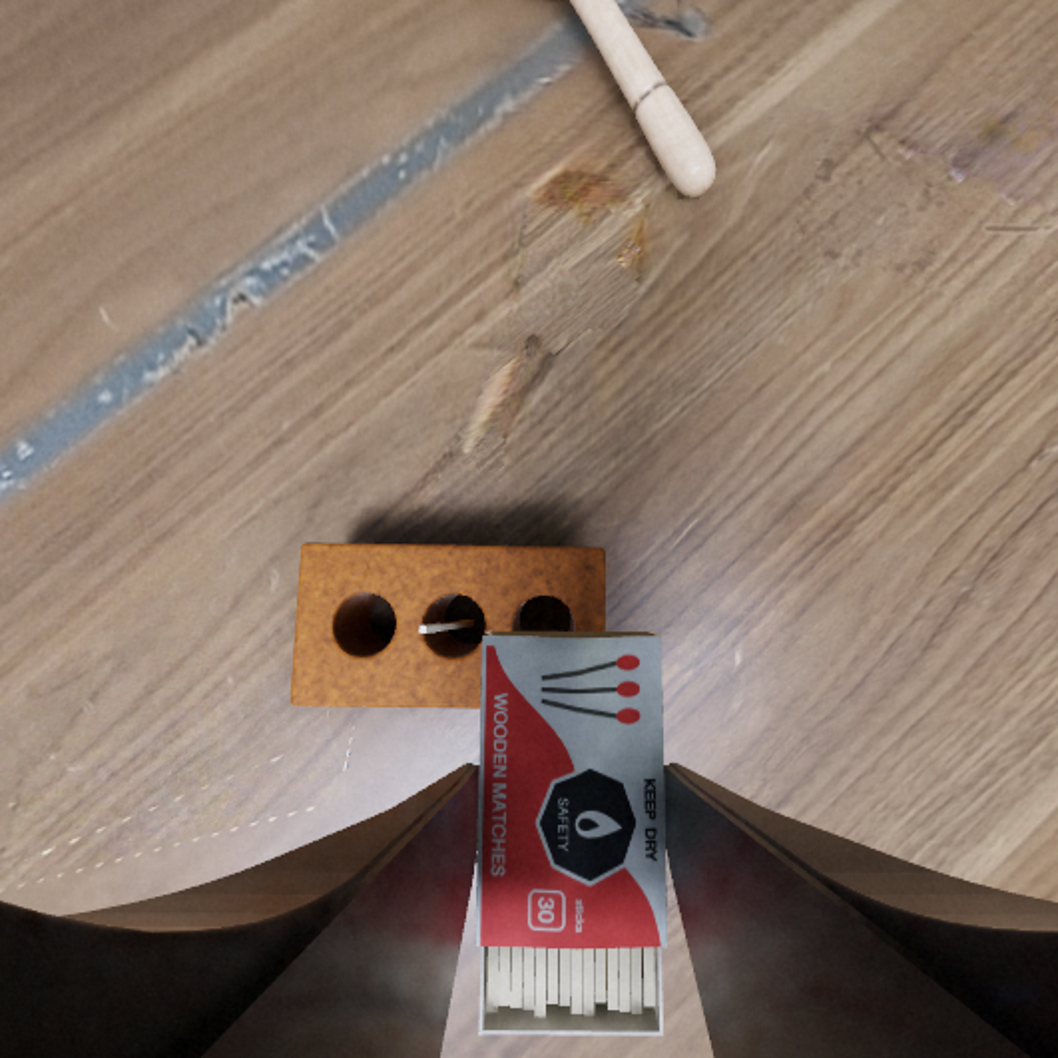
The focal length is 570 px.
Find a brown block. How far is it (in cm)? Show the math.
Location: (441, 676)
Endpoints: (446, 706), (449, 544)
Size in the image = √((449 − 446)² + (706 − 544)²) = 162 px
Physical size ≈ 5.1 cm
Distance from the camera = focal length × physical size ÷ size in the image = 570 × 5.1 ÷ 162 = 17.9 cm
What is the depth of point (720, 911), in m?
0.075
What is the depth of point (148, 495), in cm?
22.7
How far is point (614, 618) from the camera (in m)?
0.221
